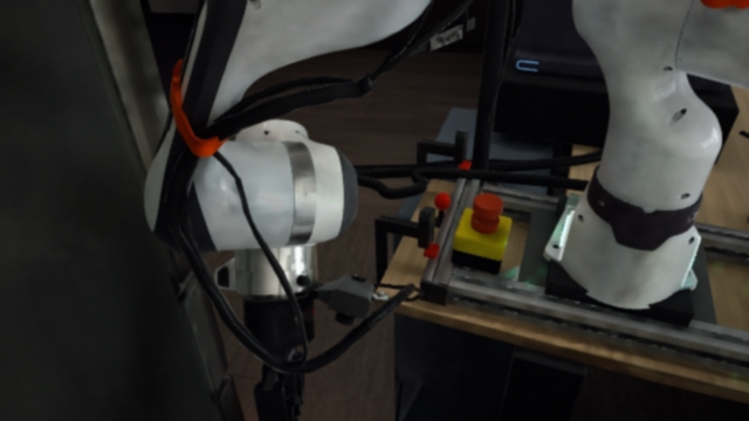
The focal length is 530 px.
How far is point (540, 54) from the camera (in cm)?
103.4
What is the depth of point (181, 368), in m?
0.716
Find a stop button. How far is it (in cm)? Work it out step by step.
Position in the image: (471, 252)
Edge pixels: (473, 268), (491, 194)
Span in pixels = sqrt((491 - 473)^2 + (268 - 194)^2) = 76 px
Physical span: about 10.7 cm
Depth = focal length * physical span / span in pixels = 530 * 10.7 / 76 = 74.6 cm
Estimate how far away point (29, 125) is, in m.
0.424
